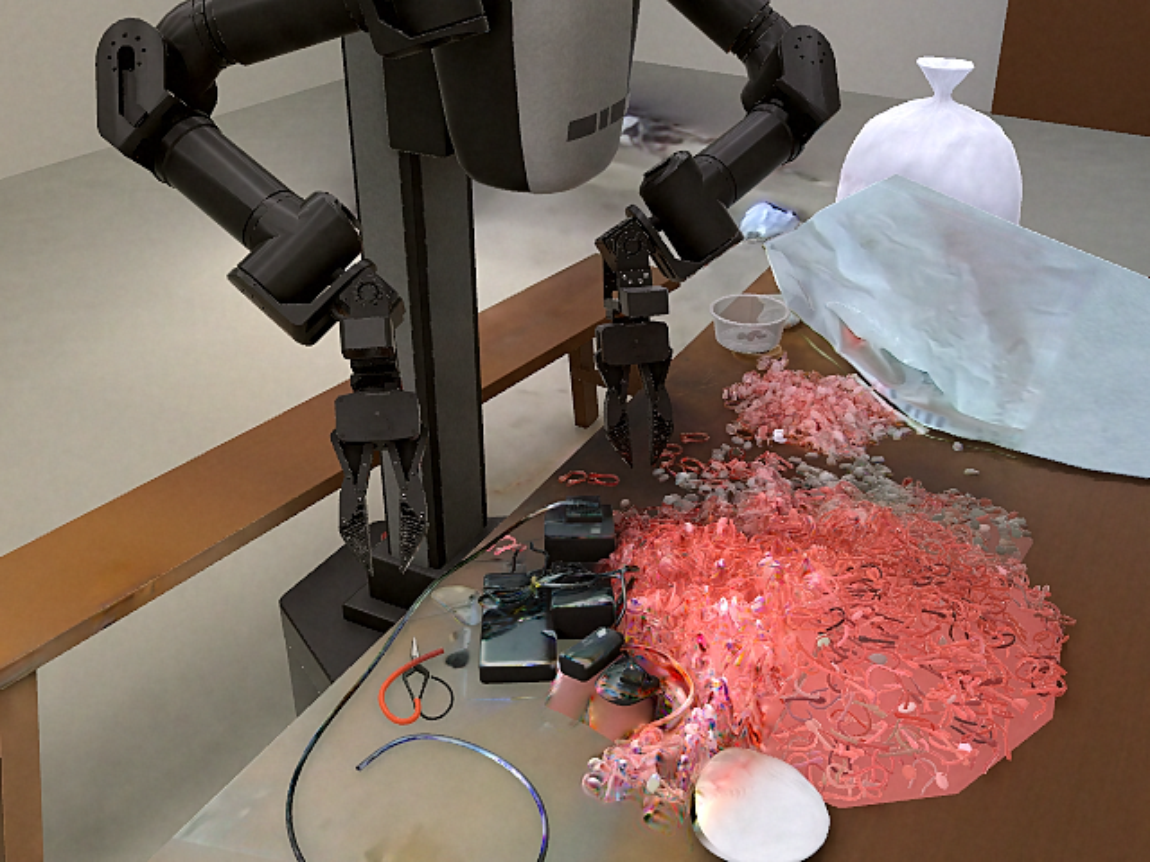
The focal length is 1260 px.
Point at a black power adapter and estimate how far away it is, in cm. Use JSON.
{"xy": [595, 652], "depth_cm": 119.4}
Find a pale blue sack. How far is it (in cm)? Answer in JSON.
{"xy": [888, 297], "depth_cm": 174.4}
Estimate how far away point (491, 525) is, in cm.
199.4
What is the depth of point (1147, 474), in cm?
154.1
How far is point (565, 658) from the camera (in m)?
1.190
